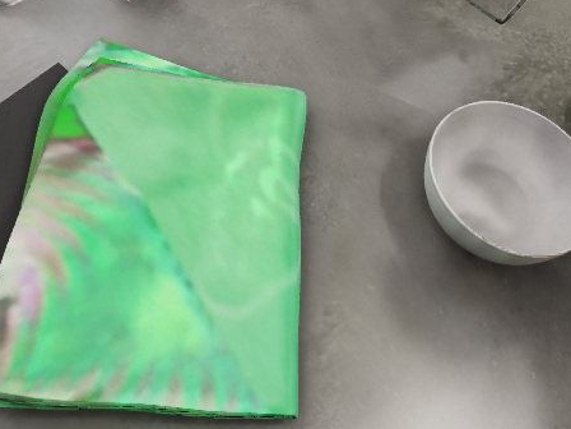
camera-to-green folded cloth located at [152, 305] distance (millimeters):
584
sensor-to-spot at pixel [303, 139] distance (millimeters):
731
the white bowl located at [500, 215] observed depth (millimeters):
723
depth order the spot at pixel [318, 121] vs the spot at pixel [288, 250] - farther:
spot at pixel [318, 121]
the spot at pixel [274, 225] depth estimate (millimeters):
651
